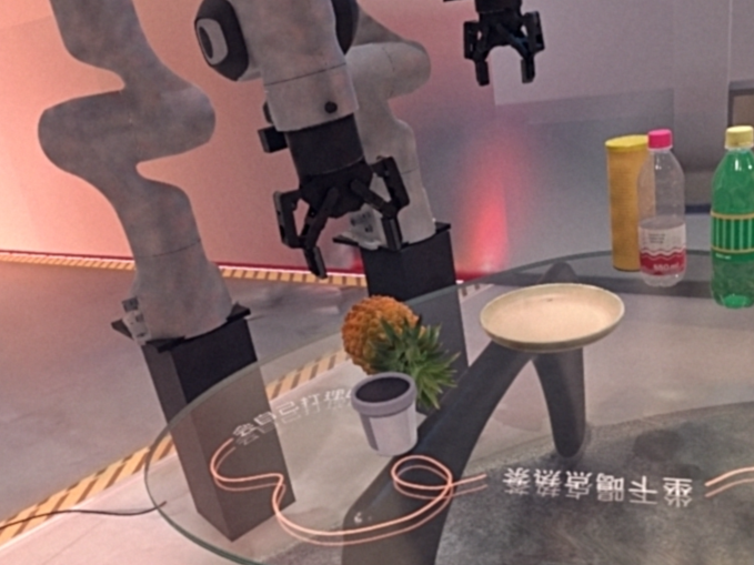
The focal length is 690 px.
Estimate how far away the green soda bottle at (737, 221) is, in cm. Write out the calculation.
True size ≈ 23.2 cm
Opposite edges: (737, 309), (739, 126)
Size in pixels = √((739 − 737)² + (309 − 126)²) = 183 px
Distance = focal length × true size ÷ size in pixels = 690 × 23.2 ÷ 183 = 87.5 cm
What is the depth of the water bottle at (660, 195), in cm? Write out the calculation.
True size ≈ 22.3 cm
Opposite edges: (660, 129), (662, 286)
Size in pixels = √((662 − 660)² + (286 − 129)²) = 157 px
Distance = focal length × true size ÷ size in pixels = 690 × 22.3 ÷ 157 = 98.0 cm
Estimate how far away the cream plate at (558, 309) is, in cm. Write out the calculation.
True size ≈ 19.5 cm
Opposite edges: (479, 318), (622, 318)
Size in pixels = 622 − 479 = 143 px
Distance = focal length × true size ÷ size in pixels = 690 × 19.5 ÷ 143 = 94.1 cm
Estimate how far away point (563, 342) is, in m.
0.851
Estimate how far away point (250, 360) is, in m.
1.193
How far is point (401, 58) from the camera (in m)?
1.321
